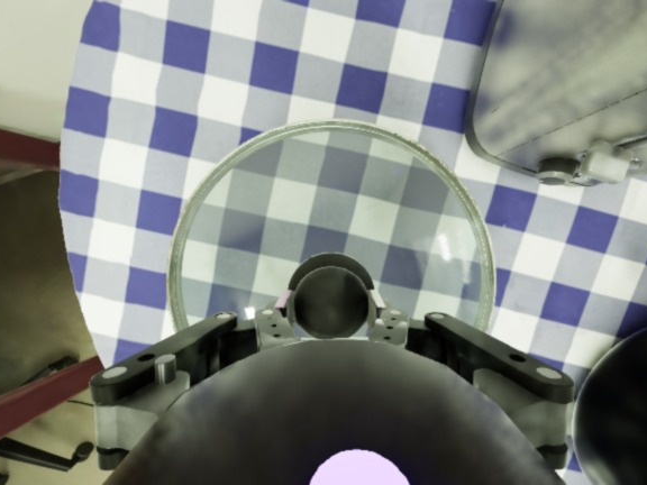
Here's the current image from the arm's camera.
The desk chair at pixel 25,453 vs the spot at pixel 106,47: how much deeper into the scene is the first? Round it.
76 cm

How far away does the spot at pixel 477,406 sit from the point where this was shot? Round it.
3 cm

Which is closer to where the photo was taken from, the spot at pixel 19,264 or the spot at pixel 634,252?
The spot at pixel 634,252

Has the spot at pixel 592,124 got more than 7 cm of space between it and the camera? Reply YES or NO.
YES

